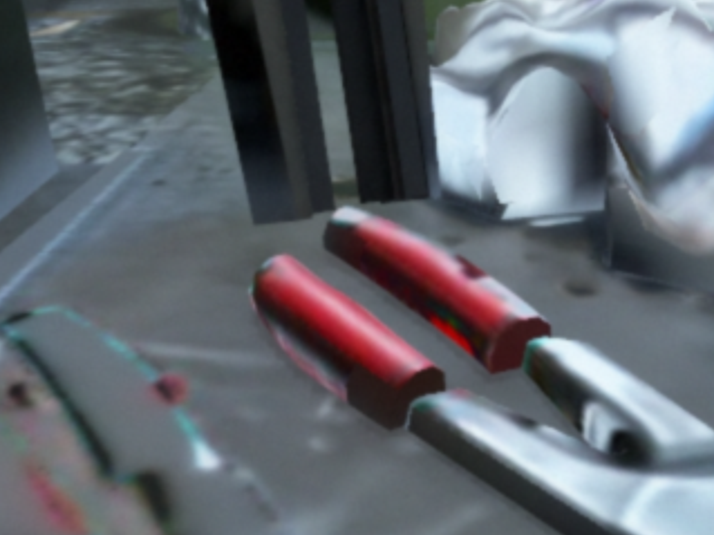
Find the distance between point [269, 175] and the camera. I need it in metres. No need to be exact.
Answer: 0.26
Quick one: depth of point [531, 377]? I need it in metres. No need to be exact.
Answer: 0.22
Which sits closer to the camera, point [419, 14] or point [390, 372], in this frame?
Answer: point [390, 372]
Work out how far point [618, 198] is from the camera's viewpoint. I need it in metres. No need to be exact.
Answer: 0.25
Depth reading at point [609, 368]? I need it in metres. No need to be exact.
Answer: 0.21
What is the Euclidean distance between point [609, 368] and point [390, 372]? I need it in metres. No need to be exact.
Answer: 0.04
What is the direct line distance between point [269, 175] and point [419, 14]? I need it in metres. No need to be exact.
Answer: 0.06
